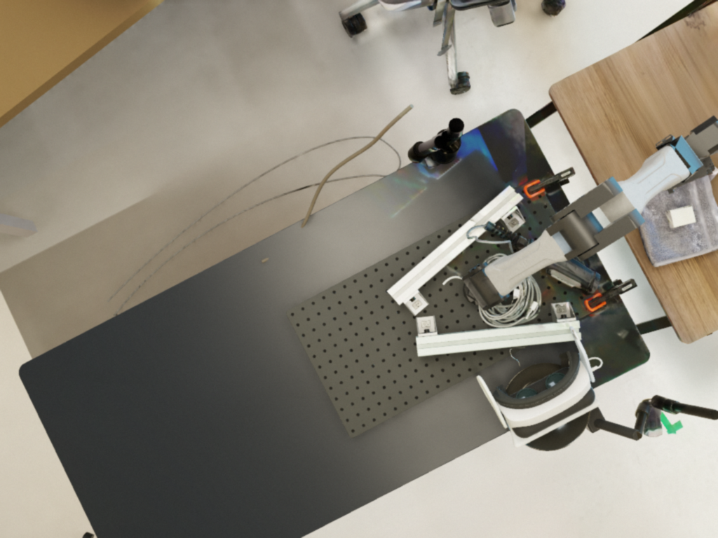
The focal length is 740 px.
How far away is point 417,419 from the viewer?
154.5 cm

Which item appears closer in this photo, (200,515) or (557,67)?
(200,515)

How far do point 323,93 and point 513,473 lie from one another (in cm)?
133.2

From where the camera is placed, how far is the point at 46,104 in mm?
2394

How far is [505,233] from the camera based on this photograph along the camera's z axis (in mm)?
1484

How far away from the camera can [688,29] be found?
5.246ft

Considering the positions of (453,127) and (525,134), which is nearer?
(453,127)

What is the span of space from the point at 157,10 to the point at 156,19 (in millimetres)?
30

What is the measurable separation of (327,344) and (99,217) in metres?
1.166

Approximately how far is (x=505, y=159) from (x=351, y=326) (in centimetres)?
48.2

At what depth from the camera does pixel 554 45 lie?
2.323 metres

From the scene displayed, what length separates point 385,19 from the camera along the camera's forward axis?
2.354m

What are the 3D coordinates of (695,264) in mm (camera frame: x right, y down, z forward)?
(718, -10, 1571)

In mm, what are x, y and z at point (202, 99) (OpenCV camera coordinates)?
(-505, -546, 2370)

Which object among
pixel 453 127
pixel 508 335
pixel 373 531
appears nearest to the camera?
pixel 453 127

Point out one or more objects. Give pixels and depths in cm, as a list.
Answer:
- headset [535, 401]: 139.6 cm
- white power adapter [686, 217]: 152.9 cm

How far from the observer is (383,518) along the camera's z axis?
2270 millimetres

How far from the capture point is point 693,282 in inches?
61.76
